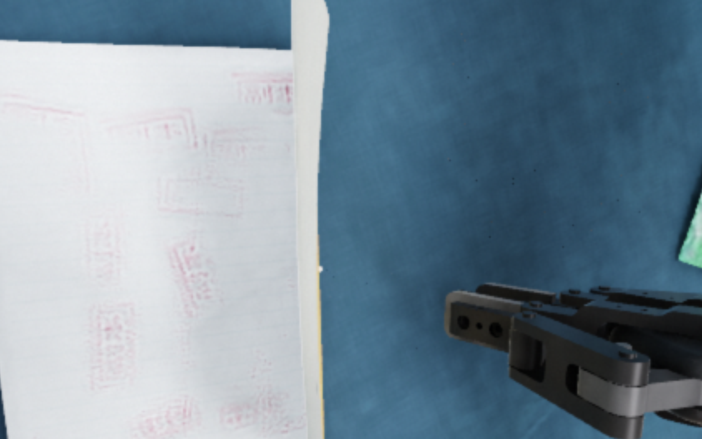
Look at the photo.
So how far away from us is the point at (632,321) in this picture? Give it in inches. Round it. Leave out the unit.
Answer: 8
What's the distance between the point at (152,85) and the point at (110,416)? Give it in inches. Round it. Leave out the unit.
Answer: 6
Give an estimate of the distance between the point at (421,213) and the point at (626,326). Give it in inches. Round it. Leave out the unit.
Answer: 5
